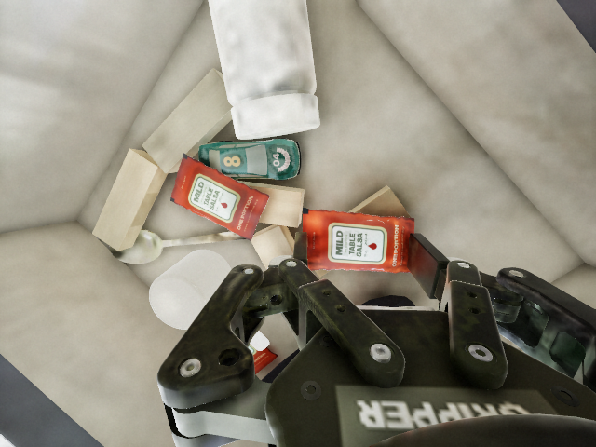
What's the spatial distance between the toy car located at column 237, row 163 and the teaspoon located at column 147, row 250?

About 0.12 metres

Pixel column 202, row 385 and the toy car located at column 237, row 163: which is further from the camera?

The toy car located at column 237, row 163

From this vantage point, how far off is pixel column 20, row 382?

About 0.15 metres

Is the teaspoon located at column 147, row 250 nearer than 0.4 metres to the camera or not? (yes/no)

Yes

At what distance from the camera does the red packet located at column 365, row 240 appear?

About 0.15 metres

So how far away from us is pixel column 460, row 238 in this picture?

About 0.18 metres

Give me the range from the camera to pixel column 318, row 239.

About 0.16 metres

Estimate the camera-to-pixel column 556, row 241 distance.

About 0.17 metres

